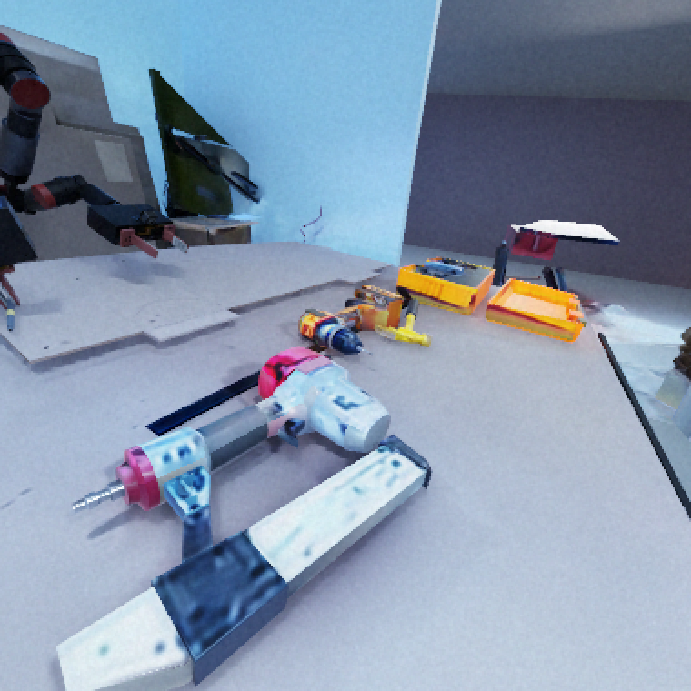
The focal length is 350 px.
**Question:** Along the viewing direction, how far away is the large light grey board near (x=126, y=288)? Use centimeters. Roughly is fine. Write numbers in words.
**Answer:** seventy-seven centimetres

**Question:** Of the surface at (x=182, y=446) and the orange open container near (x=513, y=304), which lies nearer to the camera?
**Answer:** the surface at (x=182, y=446)

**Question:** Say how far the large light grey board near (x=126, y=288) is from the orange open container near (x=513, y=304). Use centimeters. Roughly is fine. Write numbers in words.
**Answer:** one hundred four centimetres

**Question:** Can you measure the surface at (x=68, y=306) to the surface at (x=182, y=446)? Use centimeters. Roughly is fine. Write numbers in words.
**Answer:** fifty-two centimetres

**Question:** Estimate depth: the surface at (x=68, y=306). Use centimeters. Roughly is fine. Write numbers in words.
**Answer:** sixty-five centimetres

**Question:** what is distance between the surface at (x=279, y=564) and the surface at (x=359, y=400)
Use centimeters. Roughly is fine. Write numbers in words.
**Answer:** nineteen centimetres

